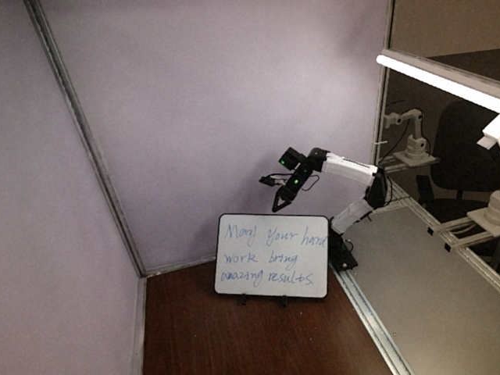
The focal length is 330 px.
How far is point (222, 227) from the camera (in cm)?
126.5
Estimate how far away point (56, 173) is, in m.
0.81
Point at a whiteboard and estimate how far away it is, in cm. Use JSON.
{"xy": [276, 257], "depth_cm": 122.6}
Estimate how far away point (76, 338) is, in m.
0.73
